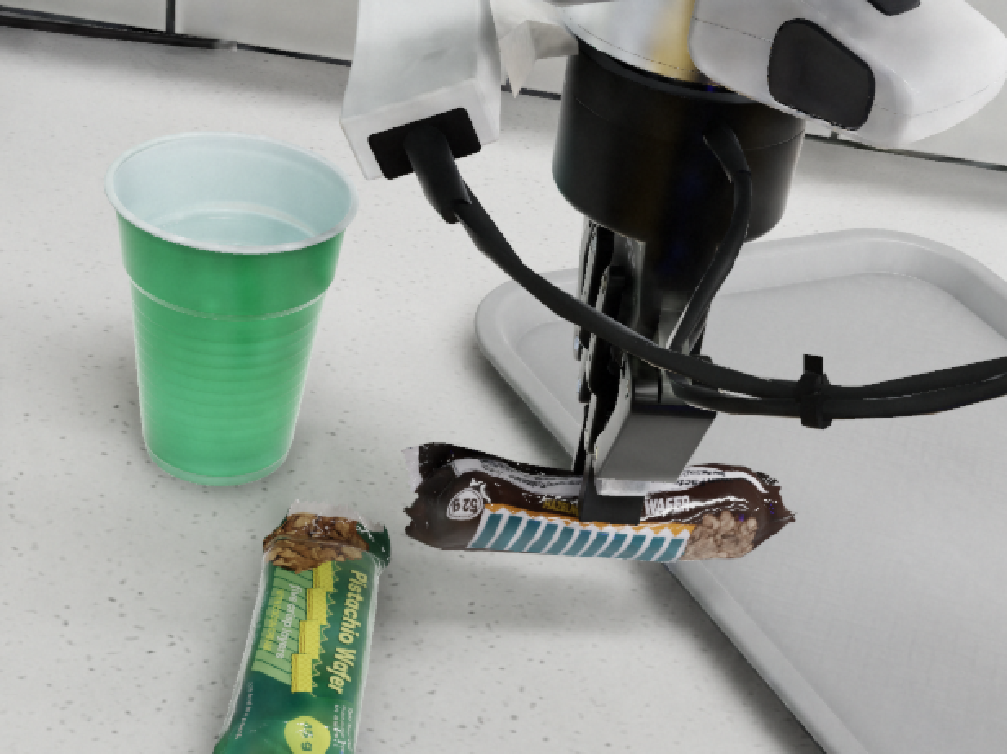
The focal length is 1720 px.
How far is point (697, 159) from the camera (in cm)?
49.5
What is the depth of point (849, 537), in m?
0.728
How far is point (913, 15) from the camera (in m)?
0.469
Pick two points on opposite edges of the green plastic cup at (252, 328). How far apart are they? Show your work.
Actual size ≈ 13.5 cm
Edge pixels: (222, 130), (274, 469)
Size in the image = √((274 − 222)² + (469 − 130)²) = 343 px
